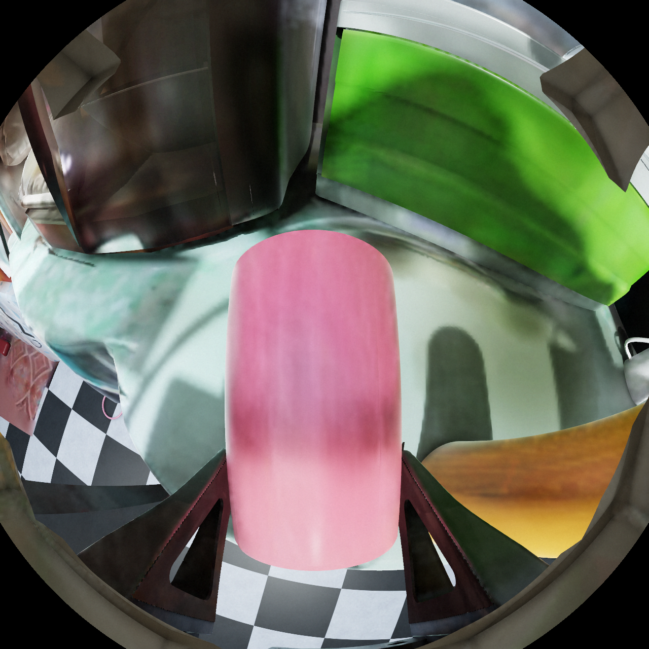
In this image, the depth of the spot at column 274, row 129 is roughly 14.8 centimetres.
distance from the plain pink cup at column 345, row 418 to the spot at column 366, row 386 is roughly 1.2 centimetres
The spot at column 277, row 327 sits 7.6 centimetres from the camera.
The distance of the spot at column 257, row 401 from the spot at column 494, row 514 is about 10.5 centimetres.
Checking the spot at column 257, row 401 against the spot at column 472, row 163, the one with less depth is the spot at column 257, row 401.
